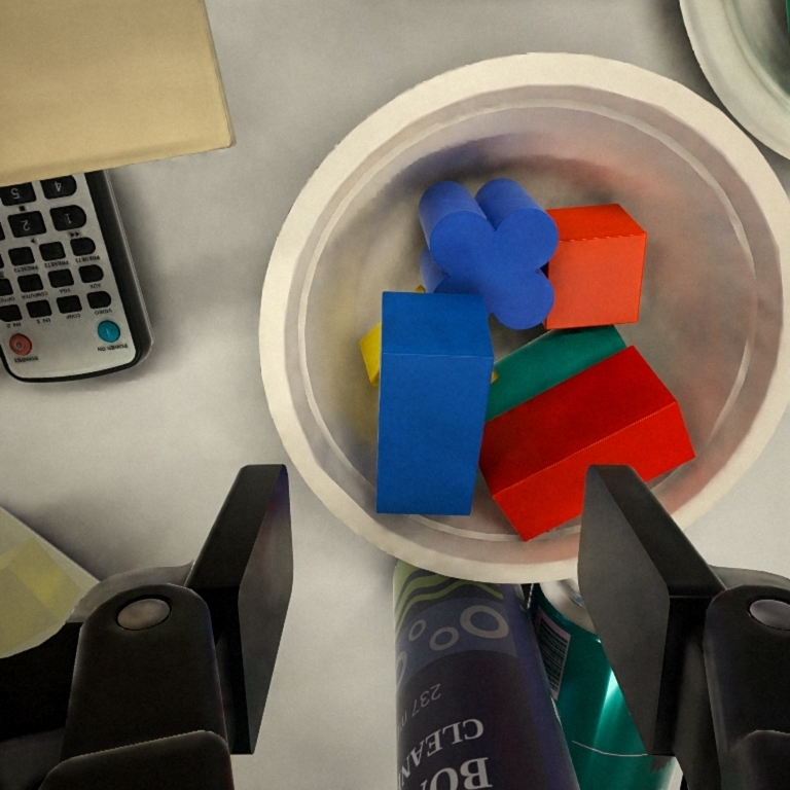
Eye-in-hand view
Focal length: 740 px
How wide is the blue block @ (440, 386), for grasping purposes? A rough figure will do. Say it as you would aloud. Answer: Three centimetres.
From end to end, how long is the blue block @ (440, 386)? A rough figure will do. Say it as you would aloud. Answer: Seven centimetres.
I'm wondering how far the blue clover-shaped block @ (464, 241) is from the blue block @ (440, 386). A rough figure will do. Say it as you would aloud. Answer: Four centimetres.
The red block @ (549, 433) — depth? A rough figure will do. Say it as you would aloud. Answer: Twenty-two centimetres.
